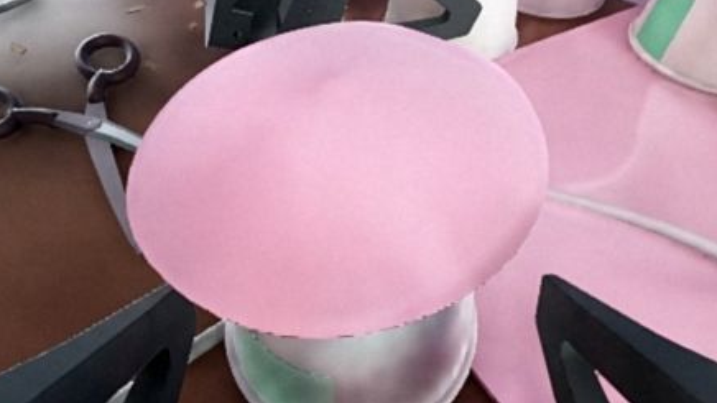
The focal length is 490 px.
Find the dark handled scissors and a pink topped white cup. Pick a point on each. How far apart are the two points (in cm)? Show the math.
Dark handled scissors: pixel (111, 134), depth ≈ 19.0 cm
Pink topped white cup: pixel (295, 237), depth ≈ 7.3 cm
Offset in the image plane ≈ 9.3 cm
Depth offset = 19.0 − 7.3 = 11.7 cm
Distance = √(offset in the image plane² + depth offset²) = √(9.3² + 11.7²) = 14.9 cm
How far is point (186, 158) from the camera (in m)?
0.084
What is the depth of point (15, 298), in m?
0.148
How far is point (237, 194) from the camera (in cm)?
7.7
